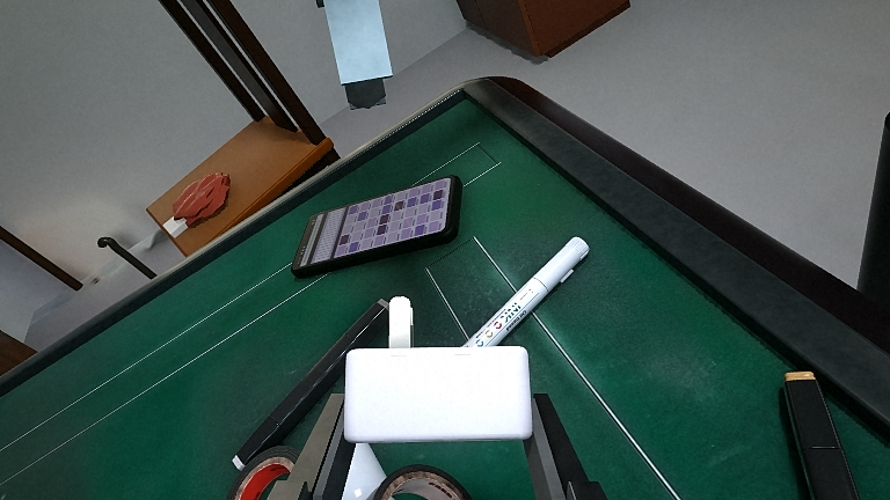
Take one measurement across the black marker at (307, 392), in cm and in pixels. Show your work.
True size: about 7.4 cm
Endpoints: (279, 424), (354, 341)
Size in pixels = sqrt((354 - 279)^2 + (424 - 341)^2) = 112 px
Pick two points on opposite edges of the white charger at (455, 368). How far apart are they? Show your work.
True size: about 4.8 cm
Endpoints: (345, 371), (528, 367)
Size in pixels = sqrt((528 - 345)^2 + (371 - 367)^2) = 183 px
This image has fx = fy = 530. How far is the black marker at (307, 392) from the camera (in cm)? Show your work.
Distance = focal length * true size / size in pixels = 530 * 7.4 / 112 = 35.0 cm
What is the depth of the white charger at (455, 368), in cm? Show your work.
Distance = focal length * true size / size in pixels = 530 * 4.8 / 183 = 13.9 cm
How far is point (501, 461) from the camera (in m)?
0.293
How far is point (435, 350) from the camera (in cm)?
14.1
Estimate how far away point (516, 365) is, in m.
0.139
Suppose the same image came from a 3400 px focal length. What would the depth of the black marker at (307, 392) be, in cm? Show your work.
Distance = focal length * true size / size in pixels = 3400 * 7.4 / 112 = 224.6 cm
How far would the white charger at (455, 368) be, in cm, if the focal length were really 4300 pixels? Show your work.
Distance = focal length * true size / size in pixels = 4300 * 4.8 / 183 = 112.8 cm
